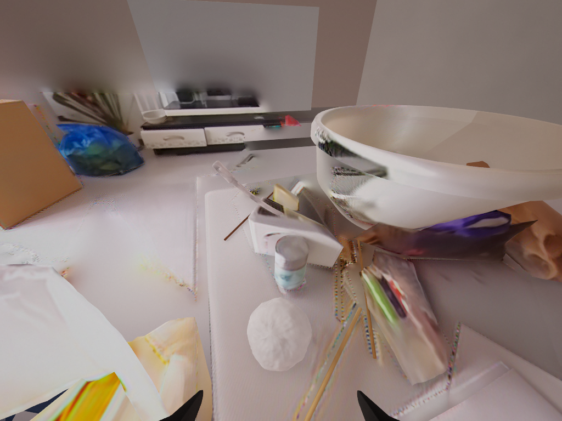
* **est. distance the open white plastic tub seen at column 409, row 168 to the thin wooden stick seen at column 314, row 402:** 25.0 centimeters
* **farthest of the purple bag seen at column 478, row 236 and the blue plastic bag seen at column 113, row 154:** the blue plastic bag
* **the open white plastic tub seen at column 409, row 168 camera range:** 20.1 centimeters
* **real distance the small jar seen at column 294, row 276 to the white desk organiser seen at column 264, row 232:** 8.2 centimeters
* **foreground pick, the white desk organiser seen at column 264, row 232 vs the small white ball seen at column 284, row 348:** the small white ball
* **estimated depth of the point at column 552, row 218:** 35.1 centimeters
